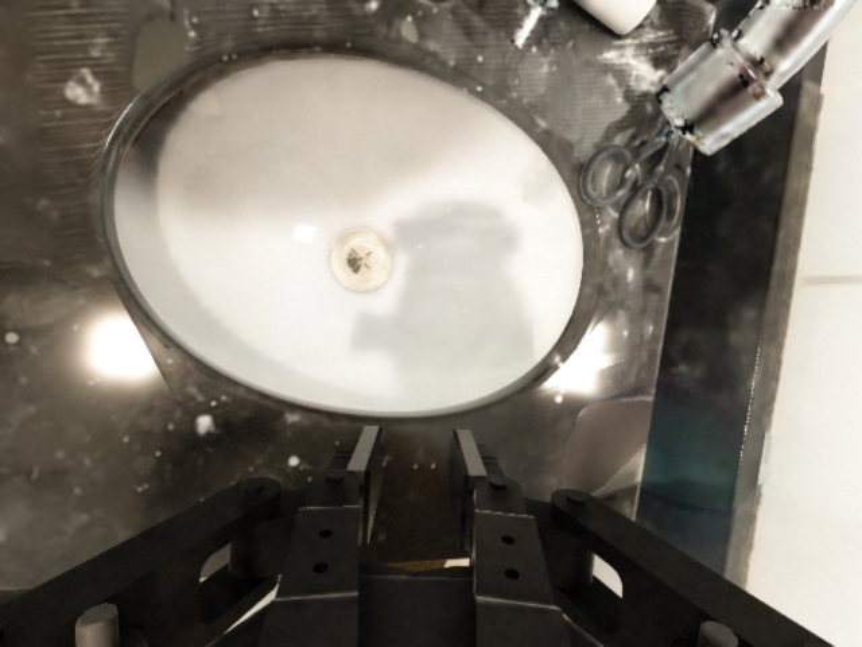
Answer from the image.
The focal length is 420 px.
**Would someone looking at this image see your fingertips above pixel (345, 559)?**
Yes.

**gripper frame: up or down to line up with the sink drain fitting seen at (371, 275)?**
Up.

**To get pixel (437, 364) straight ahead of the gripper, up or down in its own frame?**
Down.

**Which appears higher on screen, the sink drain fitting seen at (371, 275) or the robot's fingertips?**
The sink drain fitting seen at (371, 275).

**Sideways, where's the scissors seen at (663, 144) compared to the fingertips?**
19.3 cm to the right.

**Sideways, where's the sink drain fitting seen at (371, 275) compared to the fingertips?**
4.4 cm to the left.

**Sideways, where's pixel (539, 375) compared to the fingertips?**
9.1 cm to the right.

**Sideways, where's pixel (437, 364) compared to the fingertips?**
1.6 cm to the right.

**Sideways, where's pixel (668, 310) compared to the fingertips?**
20.8 cm to the right.

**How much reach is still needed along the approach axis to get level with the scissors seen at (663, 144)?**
20.2 cm.

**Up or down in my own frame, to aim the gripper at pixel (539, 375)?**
Down.

